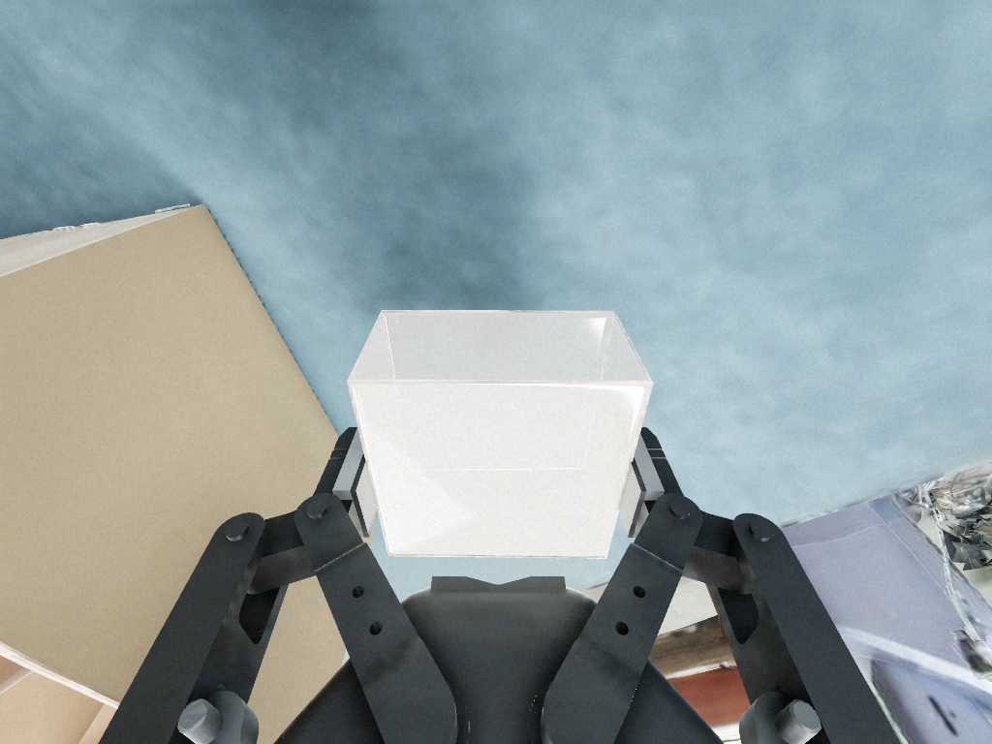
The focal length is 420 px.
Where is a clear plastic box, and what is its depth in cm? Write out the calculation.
Position in the image: (447, 439)
Edges: (358, 431), (639, 435)
Size in the image = sqrt((639 - 358)**2 + (435 - 431)**2) = 281 px
True size ~ 8.1 cm
Depth = focal length * true size / size in the image = 420 * 8.1 / 281 = 12.1 cm
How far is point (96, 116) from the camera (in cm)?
17.1
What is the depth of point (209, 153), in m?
0.178
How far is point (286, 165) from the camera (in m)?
0.180
